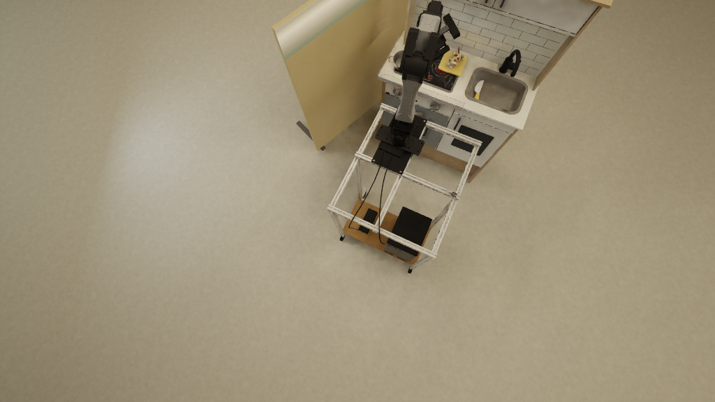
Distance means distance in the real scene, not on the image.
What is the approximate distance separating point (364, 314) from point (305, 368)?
1.382ft

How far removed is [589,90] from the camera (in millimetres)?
2085

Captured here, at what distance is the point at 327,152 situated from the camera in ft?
6.629

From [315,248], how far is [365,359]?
2.202 feet

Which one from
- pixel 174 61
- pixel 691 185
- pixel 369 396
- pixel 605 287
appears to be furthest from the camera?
pixel 174 61

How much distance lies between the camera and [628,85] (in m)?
2.085

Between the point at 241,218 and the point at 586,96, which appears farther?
the point at 586,96

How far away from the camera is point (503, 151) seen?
1978 millimetres

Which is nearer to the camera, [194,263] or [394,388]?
[394,388]

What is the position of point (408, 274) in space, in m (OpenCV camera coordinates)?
(0.299, 0.429, 1.775)

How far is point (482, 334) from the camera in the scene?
5.474 ft

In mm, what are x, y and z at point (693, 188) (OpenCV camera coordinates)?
(2054, -75, 1861)

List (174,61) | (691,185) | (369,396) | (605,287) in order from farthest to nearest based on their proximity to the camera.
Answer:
(174,61) > (691,185) > (605,287) > (369,396)

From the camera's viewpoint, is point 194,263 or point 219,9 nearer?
point 194,263

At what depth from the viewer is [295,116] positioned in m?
2.108

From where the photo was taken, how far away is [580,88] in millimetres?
2092

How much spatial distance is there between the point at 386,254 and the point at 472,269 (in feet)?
1.651

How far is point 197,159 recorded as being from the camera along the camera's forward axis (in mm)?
2040

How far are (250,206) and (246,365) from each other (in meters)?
0.908

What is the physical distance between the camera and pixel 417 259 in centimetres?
171.2

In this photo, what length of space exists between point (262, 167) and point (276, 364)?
3.865ft

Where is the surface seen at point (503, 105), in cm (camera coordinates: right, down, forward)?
(66.1, -43.1, 137.8)

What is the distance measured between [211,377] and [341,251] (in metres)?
0.974
